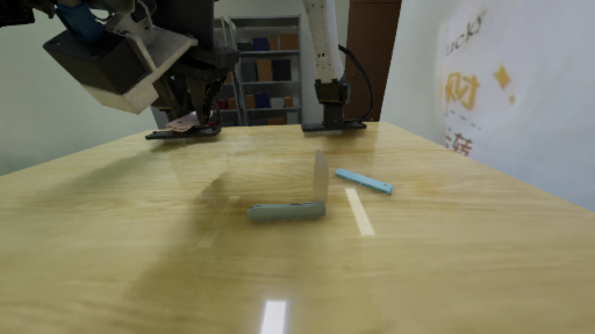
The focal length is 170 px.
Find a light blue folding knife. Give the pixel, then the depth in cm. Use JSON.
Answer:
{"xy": [368, 183], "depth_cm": 25.6}

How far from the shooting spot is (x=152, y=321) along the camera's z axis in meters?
0.120

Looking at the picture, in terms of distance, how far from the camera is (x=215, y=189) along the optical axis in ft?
0.895

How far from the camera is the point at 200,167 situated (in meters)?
0.351

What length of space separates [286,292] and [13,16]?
1.495 ft

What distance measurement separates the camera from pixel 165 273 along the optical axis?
0.151 metres

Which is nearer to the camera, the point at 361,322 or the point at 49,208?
the point at 361,322

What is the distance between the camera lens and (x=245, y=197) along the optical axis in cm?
25.0

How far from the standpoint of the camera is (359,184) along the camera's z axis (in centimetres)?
27.0

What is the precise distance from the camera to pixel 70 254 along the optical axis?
0.565 ft

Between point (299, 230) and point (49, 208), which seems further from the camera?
point (49, 208)

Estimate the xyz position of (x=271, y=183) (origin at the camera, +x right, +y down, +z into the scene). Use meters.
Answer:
(-0.043, 0.027, 0.283)

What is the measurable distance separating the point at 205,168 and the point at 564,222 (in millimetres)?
501

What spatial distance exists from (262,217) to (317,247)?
0.070 m

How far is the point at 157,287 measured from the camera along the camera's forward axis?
0.462 feet

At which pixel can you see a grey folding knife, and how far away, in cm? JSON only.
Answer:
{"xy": [315, 211], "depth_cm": 20.1}

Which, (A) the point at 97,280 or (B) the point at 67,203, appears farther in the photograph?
(B) the point at 67,203

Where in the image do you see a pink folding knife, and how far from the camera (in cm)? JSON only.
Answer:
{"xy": [183, 126], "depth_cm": 21.1}

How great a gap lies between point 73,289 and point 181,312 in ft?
0.333

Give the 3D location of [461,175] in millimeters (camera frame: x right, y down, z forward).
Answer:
(270, 14, 285)
